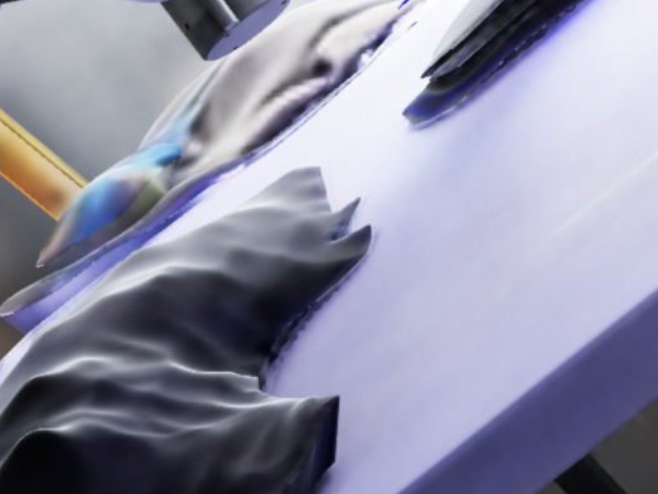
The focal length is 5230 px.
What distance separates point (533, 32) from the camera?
332.4 centimetres

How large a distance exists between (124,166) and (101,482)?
77.2 centimetres

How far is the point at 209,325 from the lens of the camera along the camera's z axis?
126.31 inches

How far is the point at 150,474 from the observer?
2.963m

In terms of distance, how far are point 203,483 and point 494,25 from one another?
53.7cm

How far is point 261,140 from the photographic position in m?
3.640

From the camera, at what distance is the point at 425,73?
3.408 meters

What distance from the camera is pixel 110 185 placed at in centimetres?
369.6

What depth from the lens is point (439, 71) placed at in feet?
11.108

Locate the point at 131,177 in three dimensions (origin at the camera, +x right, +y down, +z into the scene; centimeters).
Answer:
(-13.9, -4.9, 369.3)

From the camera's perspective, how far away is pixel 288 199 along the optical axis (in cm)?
341.8

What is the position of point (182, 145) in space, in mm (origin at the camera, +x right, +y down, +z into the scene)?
(-104, -72, 3712)

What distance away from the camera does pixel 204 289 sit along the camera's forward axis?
3.242m

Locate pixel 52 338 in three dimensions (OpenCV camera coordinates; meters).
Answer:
(-0.173, 0.057, 3.271)
